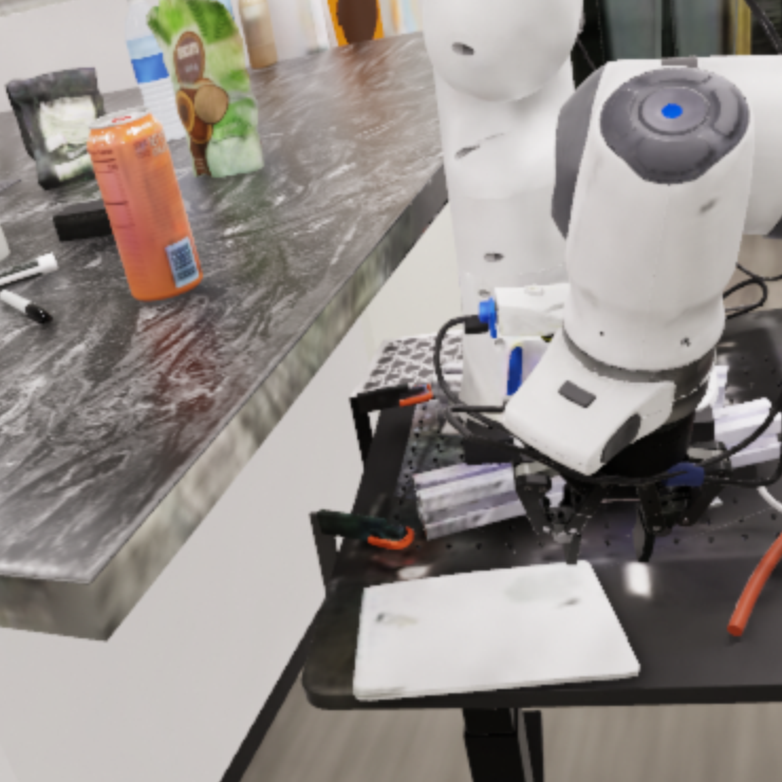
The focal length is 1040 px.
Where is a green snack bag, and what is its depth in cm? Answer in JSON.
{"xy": [191, 24], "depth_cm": 120.6}
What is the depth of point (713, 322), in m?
0.57
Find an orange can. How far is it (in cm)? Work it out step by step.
Position in the image: (140, 153)
Edge pixels: (117, 112), (173, 300)
Apparent span = √((173 - 117)² + (300 - 112)²) = 196 px
Real span ≈ 16.4 cm
Distance = focal length · real span / apparent span = 1040 · 16.4 / 196 = 87.0 cm
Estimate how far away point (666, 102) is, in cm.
50.5
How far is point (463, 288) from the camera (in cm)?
89.9
